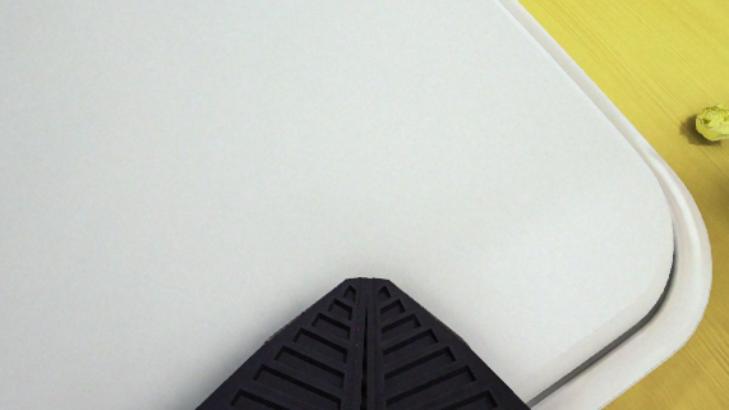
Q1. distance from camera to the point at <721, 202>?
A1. ~44.5 cm

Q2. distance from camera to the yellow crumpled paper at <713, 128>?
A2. ~45.3 cm

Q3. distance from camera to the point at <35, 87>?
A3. ~13.8 cm

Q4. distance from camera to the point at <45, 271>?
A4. ~11.4 cm

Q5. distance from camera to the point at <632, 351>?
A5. ~11.1 cm

